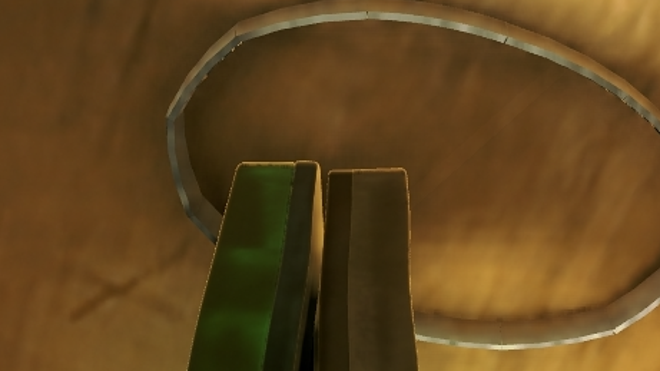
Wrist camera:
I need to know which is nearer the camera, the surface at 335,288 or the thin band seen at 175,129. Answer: I'd say the surface at 335,288.
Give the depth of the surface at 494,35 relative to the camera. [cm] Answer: 10.7cm, roughly.
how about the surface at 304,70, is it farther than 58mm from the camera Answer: yes
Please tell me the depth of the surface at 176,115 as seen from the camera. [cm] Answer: About 11.5cm.
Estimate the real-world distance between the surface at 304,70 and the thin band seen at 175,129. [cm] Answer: About 1.4cm.
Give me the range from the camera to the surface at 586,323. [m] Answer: It's roughly 0.128m from the lens.
